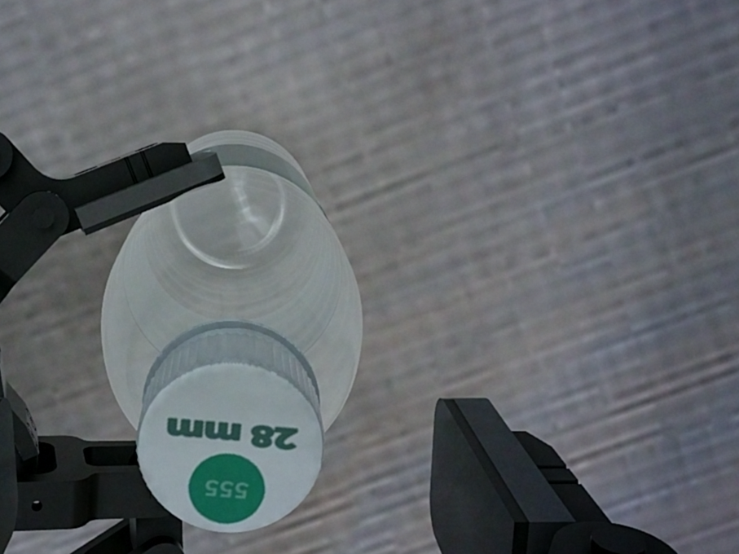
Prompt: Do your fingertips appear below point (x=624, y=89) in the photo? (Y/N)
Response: Y

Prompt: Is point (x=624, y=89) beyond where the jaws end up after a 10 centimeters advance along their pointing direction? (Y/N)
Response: Y

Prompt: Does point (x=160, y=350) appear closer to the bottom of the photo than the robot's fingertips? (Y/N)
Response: N

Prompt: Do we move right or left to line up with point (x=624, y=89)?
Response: right

